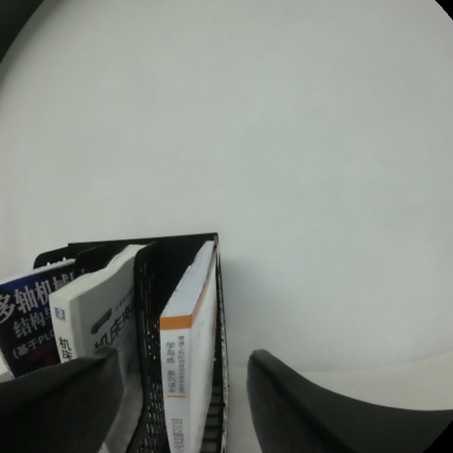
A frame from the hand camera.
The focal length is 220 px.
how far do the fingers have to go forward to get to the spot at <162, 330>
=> About 2.1 centimeters
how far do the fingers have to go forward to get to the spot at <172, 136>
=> About 29.9 centimeters
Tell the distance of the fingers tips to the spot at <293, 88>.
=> About 35.8 centimeters
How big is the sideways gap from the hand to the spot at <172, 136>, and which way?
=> Left: 4.8 centimeters
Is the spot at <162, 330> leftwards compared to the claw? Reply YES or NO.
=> YES
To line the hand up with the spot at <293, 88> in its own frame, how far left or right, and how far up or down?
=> Right: 14.3 centimeters; up: 25.8 centimeters
